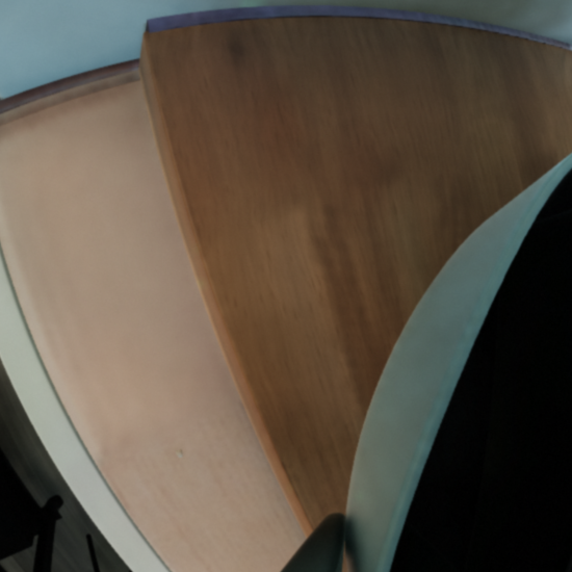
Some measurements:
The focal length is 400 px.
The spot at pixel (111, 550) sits 96 cm from the camera.
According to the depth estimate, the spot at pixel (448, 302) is 8 cm from the camera.
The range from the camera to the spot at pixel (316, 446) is 17 cm.
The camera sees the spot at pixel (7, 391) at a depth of 87 cm.
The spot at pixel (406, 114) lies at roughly 18 cm from the camera.
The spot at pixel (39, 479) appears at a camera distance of 89 cm.
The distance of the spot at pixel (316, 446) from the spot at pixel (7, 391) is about 104 cm.
